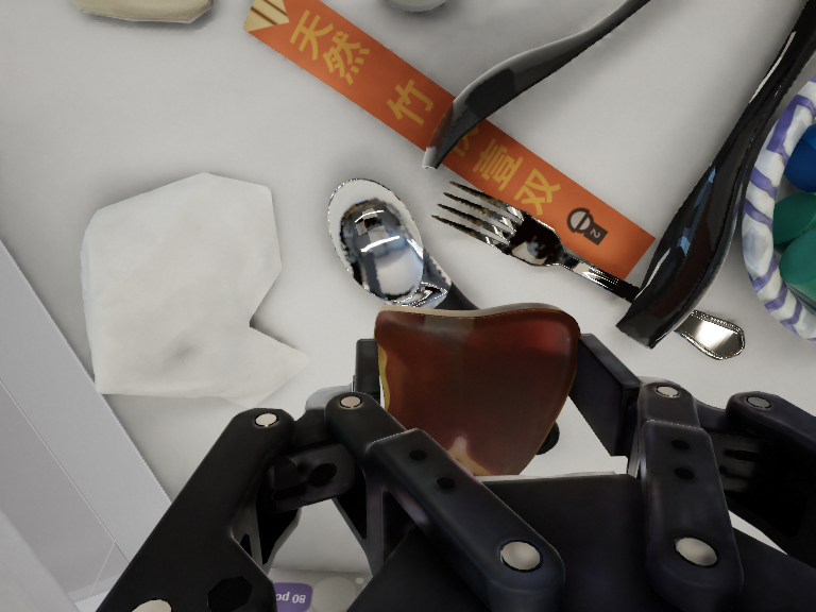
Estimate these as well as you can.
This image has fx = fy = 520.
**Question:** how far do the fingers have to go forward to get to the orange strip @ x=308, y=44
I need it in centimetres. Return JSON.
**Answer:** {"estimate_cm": 10.7}

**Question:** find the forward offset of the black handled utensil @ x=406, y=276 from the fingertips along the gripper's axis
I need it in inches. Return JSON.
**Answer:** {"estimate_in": 3.5}

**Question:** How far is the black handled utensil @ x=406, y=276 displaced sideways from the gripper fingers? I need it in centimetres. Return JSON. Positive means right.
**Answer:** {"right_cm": -1.6}

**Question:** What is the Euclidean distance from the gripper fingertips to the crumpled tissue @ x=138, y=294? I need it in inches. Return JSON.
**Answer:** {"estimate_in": 5.6}

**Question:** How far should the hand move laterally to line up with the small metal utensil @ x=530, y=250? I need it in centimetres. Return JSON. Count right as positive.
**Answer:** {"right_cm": 4.9}

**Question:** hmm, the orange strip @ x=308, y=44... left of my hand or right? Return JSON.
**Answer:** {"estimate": "left"}

